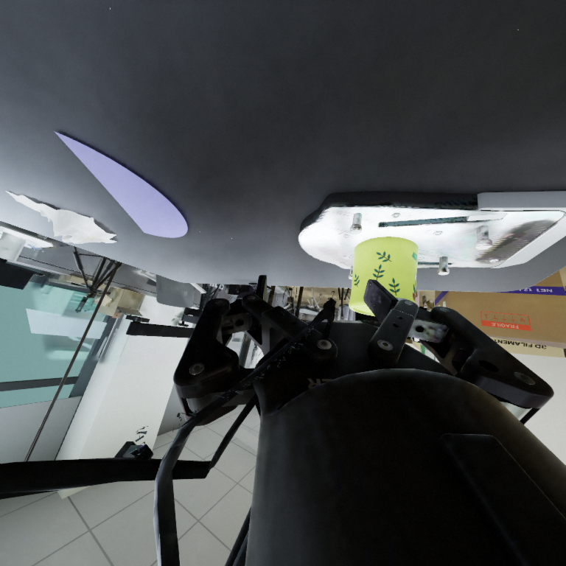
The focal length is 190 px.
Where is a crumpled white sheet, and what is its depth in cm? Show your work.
Pixel: (72, 225)
Endpoints: (54, 236), (63, 209)
Span in the image = sqrt((63 - 54)^2 + (236 - 209)^2) = 28 px
Actual span ≈ 6.6 cm
Depth = focal length * actual span / span in the image = 190 * 6.6 / 28 = 44.8 cm
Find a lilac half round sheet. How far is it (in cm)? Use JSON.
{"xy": [155, 216], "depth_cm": 36.5}
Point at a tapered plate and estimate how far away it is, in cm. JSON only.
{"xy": [468, 225], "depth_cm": 20.1}
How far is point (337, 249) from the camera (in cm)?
30.9
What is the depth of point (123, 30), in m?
0.126
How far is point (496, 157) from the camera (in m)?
0.153
